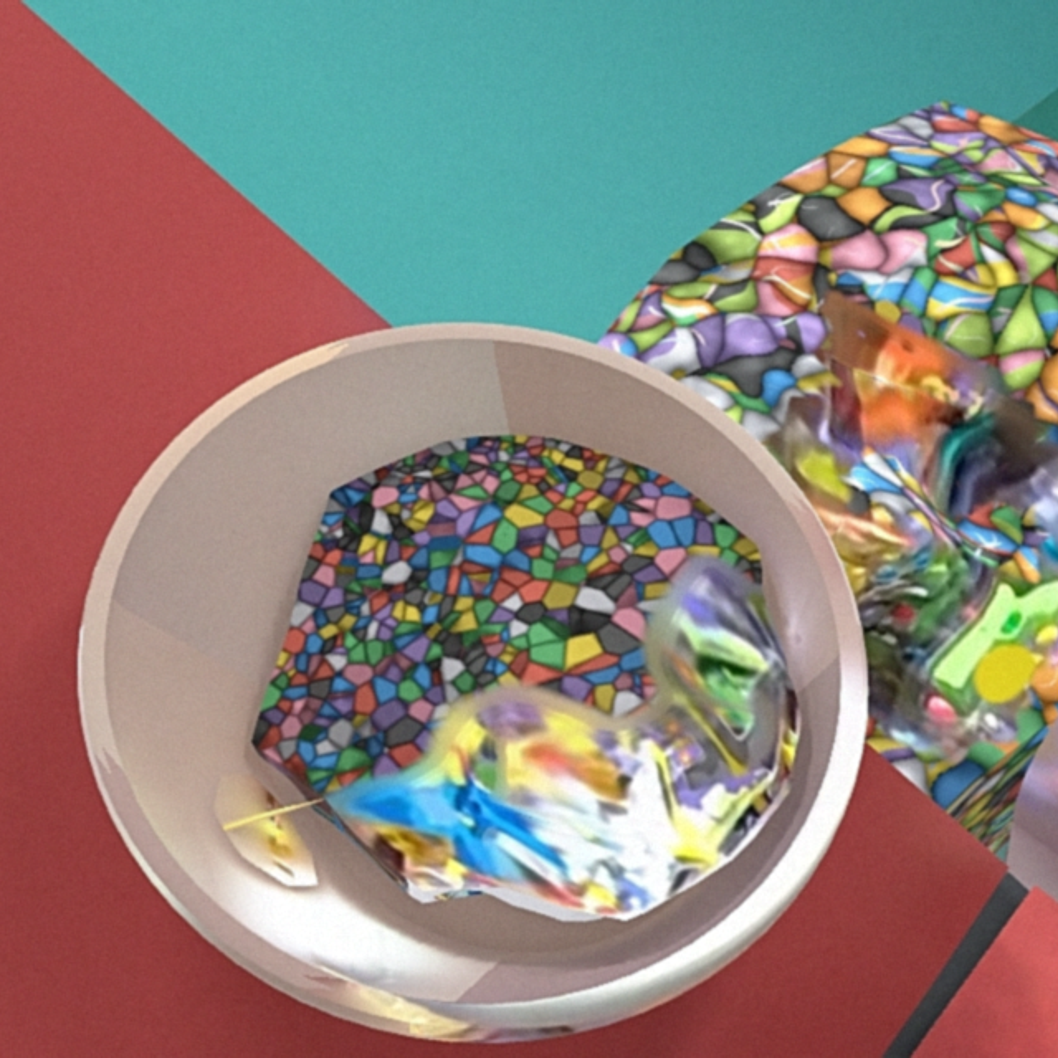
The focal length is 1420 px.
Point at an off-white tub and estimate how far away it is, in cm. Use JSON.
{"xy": [230, 607], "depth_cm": 78.1}
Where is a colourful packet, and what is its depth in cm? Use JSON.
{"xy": [448, 800], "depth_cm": 71.4}
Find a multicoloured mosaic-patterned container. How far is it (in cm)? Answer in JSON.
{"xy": [1048, 293], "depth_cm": 119.0}
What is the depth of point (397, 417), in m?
0.83
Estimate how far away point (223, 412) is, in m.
0.78
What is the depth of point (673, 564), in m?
0.77
